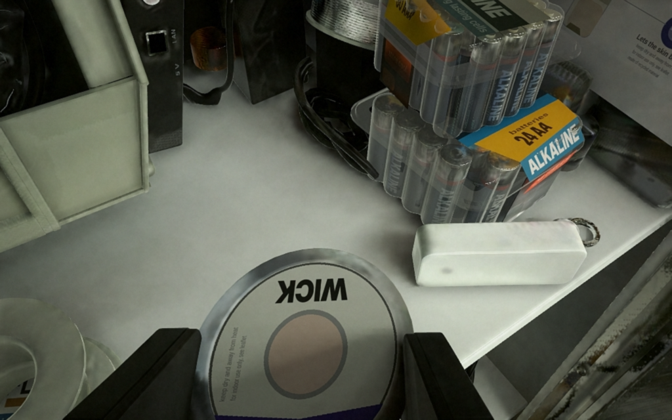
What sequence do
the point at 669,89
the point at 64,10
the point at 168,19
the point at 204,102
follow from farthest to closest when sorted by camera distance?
the point at 204,102 > the point at 168,19 > the point at 669,89 > the point at 64,10

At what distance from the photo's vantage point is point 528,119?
0.23 metres

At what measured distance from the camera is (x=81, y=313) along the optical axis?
0.23 m

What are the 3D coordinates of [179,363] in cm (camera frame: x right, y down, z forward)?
(-2.6, 2.6, 8.9)

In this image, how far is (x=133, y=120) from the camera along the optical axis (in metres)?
0.20

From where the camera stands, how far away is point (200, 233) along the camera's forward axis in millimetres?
256

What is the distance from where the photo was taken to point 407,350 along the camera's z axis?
9.6cm

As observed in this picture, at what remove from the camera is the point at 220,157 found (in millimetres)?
290

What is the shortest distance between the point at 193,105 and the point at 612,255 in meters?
0.24

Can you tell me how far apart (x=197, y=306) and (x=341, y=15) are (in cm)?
15.1

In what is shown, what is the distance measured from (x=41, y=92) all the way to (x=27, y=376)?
0.10 m

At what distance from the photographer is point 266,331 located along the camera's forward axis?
0.10 m

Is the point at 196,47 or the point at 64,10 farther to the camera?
the point at 196,47

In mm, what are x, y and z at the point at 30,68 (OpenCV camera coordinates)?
(-115, -53, 201)

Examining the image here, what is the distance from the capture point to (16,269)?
242 mm

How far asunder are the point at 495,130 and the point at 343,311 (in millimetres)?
150

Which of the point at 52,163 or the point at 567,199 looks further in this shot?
the point at 567,199
